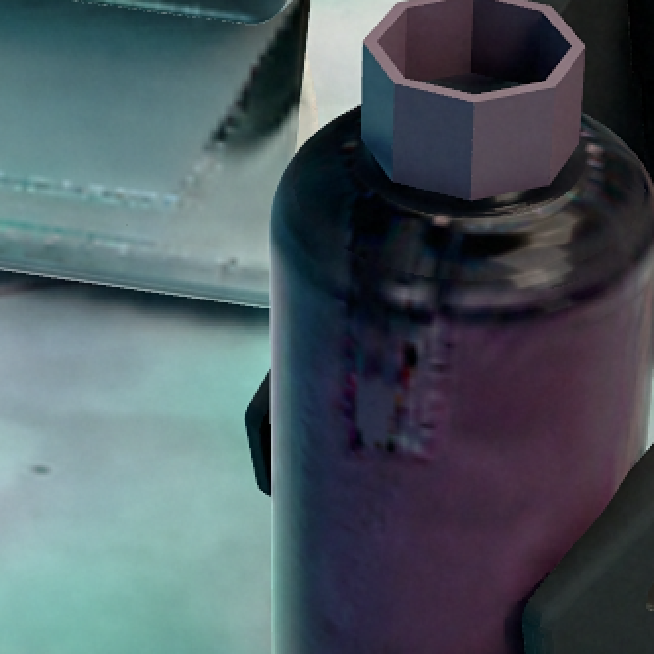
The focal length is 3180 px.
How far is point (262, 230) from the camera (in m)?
0.530
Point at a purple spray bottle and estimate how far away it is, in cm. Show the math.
Location: (444, 319)
Endpoints: (271, 435), (648, 435)
Apparent size = 648 − 271 = 377 px
Physical size ≈ 4.3 cm
Depth = focal length × physical size / apparent size = 3180 × 4.3 / 377 = 36.3 cm
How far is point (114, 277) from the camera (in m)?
0.534
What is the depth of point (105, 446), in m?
0.506
